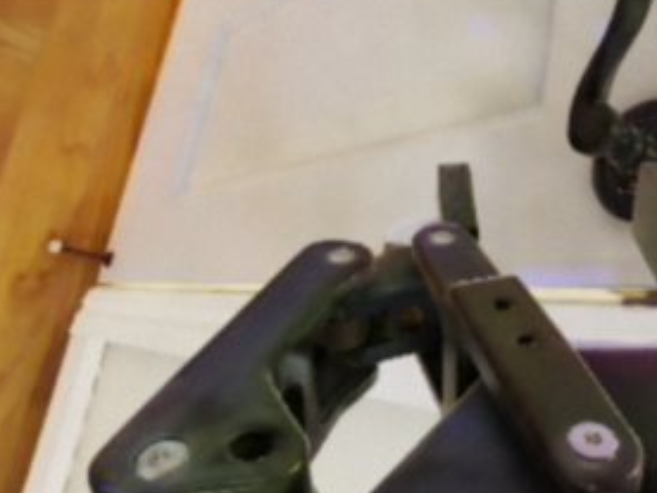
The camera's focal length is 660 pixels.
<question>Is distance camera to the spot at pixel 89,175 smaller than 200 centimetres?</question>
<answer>Yes</answer>
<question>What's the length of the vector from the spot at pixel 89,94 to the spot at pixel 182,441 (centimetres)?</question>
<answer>About 106.7 centimetres apart.</answer>
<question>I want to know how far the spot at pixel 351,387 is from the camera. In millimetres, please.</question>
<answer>Maybe 124 millimetres.</answer>
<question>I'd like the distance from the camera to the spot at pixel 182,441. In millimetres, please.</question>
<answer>It's about 85 millimetres away.</answer>
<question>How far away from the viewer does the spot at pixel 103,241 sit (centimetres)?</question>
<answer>107.6 centimetres from the camera.</answer>
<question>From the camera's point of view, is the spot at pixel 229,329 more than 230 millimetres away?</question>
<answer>No</answer>
